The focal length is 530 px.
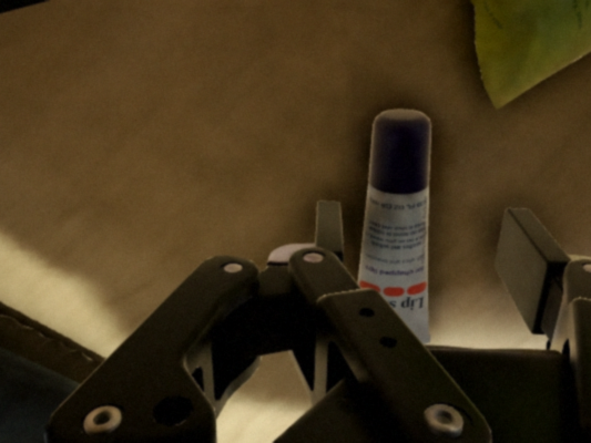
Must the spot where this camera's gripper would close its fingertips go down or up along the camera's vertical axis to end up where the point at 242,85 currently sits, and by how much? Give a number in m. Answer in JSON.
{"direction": "up", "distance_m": 0.043}

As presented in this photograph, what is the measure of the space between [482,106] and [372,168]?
3.9 centimetres

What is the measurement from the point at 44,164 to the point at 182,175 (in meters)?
0.043

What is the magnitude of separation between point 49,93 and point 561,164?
0.515ft

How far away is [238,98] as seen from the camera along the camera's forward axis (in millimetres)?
157

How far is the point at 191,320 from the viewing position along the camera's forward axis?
10.0 centimetres

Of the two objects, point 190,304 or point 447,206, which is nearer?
point 190,304

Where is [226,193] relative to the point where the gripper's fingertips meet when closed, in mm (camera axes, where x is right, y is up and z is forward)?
(-62, 12, 0)

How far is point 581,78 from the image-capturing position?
0.151 m

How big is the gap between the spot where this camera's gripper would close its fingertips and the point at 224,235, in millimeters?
64

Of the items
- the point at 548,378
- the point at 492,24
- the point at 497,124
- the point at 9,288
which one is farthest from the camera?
the point at 9,288

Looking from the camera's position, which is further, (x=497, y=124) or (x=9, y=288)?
(x=9, y=288)

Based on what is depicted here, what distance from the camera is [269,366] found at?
19.9cm

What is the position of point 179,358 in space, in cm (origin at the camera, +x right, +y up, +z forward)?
(-1.9, -2.3, 8.9)

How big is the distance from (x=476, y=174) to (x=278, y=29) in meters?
0.075

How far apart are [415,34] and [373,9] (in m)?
0.014

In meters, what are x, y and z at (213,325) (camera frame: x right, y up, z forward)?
(-0.016, -0.020, 0.103)

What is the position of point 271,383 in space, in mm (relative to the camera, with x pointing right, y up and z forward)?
(-9, -62, 202)

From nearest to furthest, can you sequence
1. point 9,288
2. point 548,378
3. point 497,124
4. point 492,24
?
point 548,378 → point 492,24 → point 497,124 → point 9,288

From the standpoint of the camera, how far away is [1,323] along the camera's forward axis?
0.608 feet

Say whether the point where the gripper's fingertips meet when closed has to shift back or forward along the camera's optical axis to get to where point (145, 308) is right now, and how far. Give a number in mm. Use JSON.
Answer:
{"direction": "forward", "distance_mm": 19}

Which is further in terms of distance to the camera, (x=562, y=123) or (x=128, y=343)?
(x=562, y=123)

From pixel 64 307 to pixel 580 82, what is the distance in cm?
18.4

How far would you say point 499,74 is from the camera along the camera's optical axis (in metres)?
0.142

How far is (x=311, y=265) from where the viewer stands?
119 mm

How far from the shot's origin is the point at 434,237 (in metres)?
0.174

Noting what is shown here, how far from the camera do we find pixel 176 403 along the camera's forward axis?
81mm
